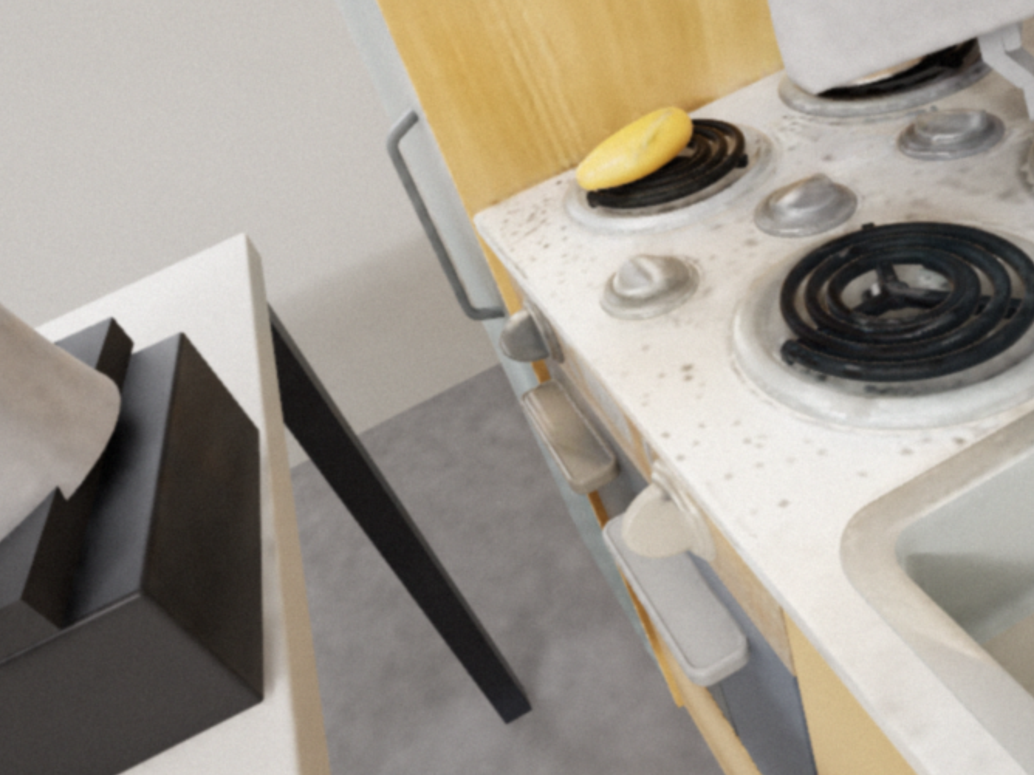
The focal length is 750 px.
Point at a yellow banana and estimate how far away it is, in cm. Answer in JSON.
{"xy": [664, 130], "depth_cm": 41.9}
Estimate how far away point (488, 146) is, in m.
0.489
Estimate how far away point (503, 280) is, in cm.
54.3
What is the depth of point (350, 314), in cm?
146.7
